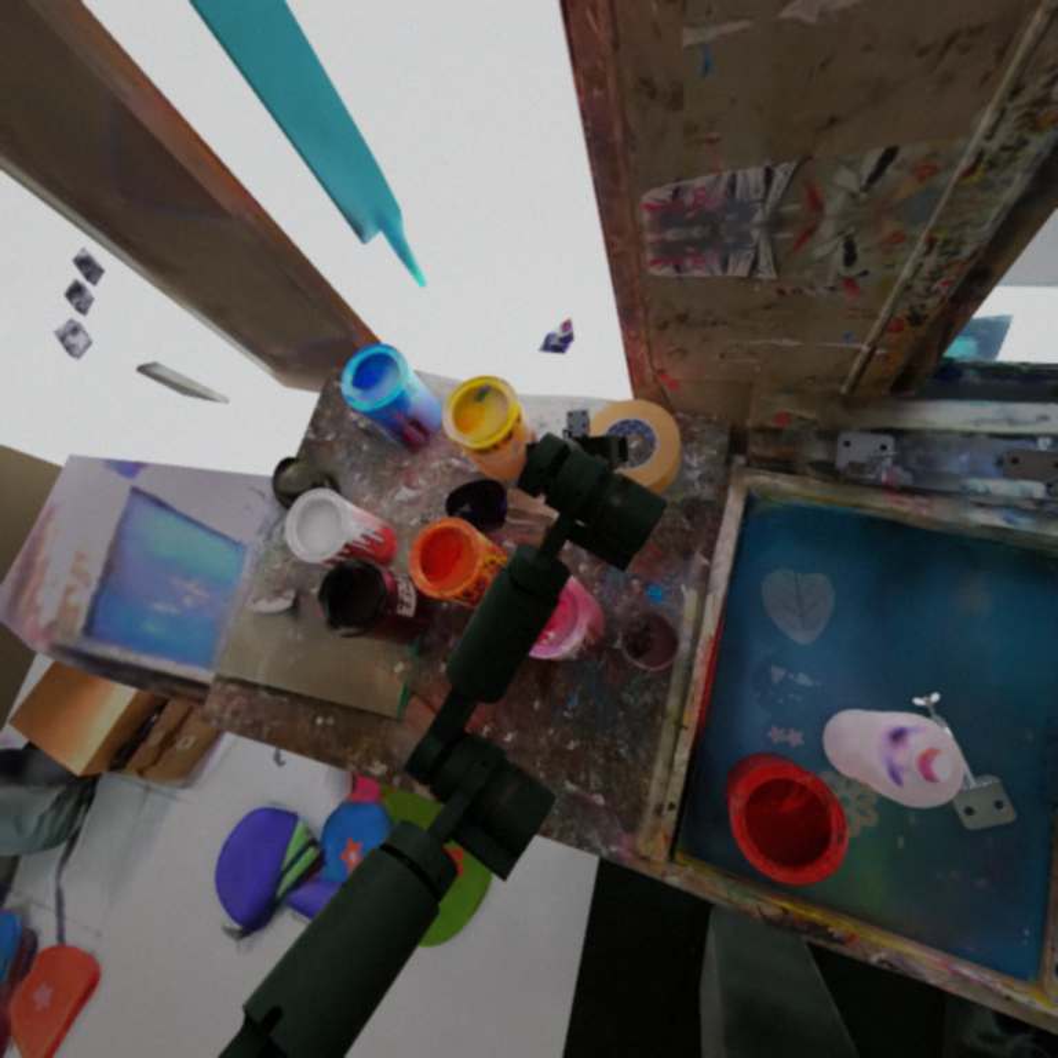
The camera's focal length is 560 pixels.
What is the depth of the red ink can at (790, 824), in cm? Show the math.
Real size ≈ 15.0 cm
Opposite edges: (726, 782), (841, 859)
Size in pixels = √((841 − 726)² + (859 − 782)²) = 138 px
Distance = focal length × real size / size in pixels = 560 × 15.0 / 138 = 60.9 cm
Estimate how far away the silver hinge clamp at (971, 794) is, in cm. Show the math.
Real size ≈ 5.7 cm
Opposite edges: (953, 803), (1001, 781)
Size in pixels = √((1001 − 953)² + (803 − 781)²) = 53 px
Distance = focal length × real size / size in pixels = 560 × 5.7 / 53 = 60.2 cm
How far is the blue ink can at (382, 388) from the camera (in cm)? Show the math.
Real size ≈ 18.3 cm
Opposite edges: (355, 353), (425, 442)
Size in pixels = √((425 − 355)² + (442 − 353)²) = 113 px
Distance = focal length × real size / size in pixels = 560 × 18.3 / 113 = 90.7 cm
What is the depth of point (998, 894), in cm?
63.0
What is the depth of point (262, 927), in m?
1.44
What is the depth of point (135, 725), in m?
1.44
